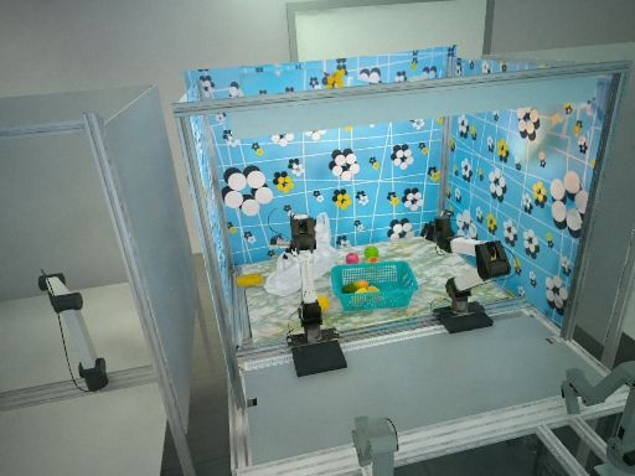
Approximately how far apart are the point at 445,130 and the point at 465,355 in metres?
1.210

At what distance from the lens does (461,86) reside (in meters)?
1.158

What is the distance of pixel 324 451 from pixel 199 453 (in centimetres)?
119.1

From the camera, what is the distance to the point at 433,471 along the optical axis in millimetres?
2021

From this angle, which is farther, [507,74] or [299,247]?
[299,247]

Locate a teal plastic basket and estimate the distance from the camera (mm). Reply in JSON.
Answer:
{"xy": [336, 275], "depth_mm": 2039}

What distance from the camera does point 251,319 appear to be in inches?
74.44

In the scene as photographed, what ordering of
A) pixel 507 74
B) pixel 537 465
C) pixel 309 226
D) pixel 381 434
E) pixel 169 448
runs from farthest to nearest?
pixel 169 448, pixel 537 465, pixel 309 226, pixel 507 74, pixel 381 434

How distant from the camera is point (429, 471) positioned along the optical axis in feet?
6.636

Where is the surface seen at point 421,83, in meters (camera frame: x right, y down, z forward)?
(0.265, -0.394, 1.132)

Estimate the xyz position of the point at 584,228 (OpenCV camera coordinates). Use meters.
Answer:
(0.886, -0.031, 1.469)

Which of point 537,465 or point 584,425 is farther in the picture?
point 537,465

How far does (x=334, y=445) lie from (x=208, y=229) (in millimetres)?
717

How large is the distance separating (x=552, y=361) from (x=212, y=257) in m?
1.209

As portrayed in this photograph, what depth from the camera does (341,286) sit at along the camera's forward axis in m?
2.061

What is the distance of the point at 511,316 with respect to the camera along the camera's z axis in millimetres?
1782

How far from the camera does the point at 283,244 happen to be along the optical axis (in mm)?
1996

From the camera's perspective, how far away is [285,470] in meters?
1.230
